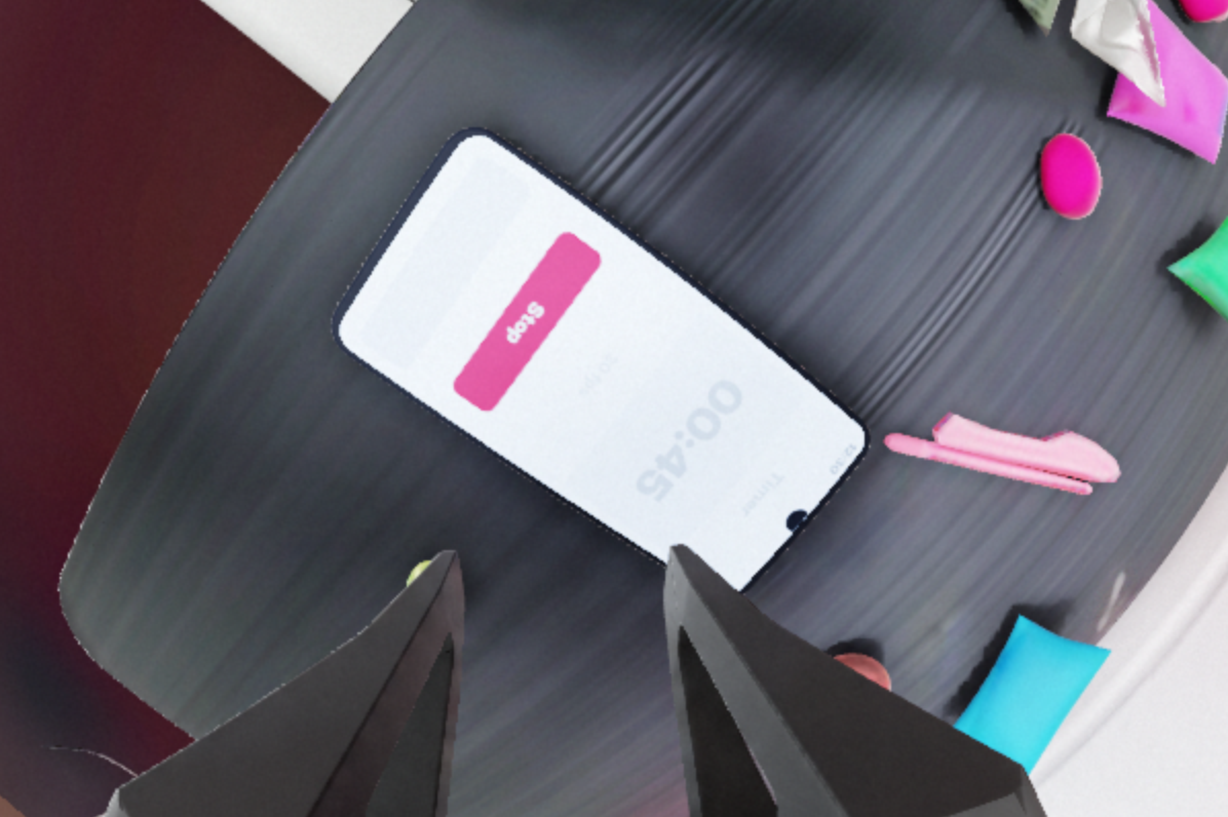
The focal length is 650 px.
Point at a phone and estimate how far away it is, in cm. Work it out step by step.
Position in the image: (514, 288)
Endpoints: (528, 480), (677, 266)
Size in the image = sqrt((677 - 528)**2 + (480 - 266)**2) = 261 px
Real size ~ 6.9 cm
Depth = focal length * real size / size in the image = 650 * 6.9 / 261 = 17.2 cm
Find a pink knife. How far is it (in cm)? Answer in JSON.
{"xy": [1066, 450], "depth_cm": 17.2}
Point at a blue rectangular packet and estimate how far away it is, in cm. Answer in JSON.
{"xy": [999, 717], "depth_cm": 17.3}
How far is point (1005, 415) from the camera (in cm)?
17.3
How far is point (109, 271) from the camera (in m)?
0.870
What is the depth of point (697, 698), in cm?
9.2
